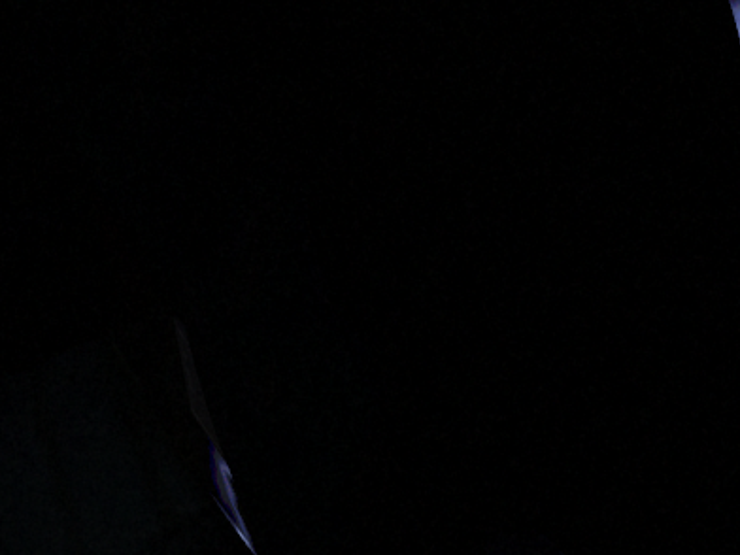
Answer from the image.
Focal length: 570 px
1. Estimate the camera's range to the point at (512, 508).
7.5 cm
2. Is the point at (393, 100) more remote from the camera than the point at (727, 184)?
yes
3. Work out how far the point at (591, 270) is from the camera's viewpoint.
8.0 cm
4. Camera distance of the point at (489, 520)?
7.3 cm
